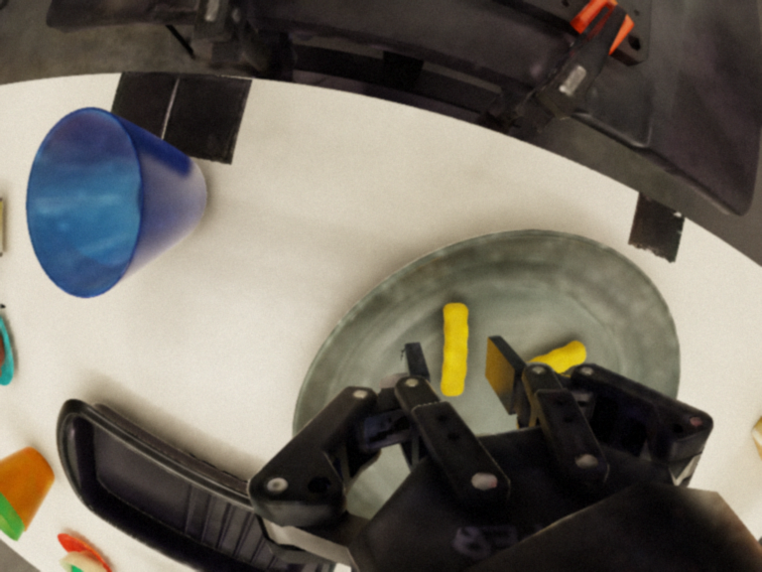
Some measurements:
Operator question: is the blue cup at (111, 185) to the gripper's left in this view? yes
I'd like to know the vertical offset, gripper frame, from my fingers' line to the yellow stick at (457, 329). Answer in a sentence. The up/down move of the end effector in its own frame that lines it up with the yellow stick at (457, 329) is 1.0cm up.
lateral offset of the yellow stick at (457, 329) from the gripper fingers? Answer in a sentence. Centering the tool tip on the yellow stick at (457, 329) calls for a sideways translation of 0.4cm right.
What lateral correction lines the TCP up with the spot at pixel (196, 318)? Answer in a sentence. The left/right displacement of the spot at pixel (196, 318) relative to the tool tip is 14.7cm left.
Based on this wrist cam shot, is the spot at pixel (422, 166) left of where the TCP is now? yes
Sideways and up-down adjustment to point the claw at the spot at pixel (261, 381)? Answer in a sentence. The horizontal and vertical correction to target the spot at pixel (261, 381) is 10.9cm left and 3.3cm down.
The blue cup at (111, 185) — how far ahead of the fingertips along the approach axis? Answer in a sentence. The along-axis distance from the fingertips to the blue cup at (111, 185) works out to 0.9cm.
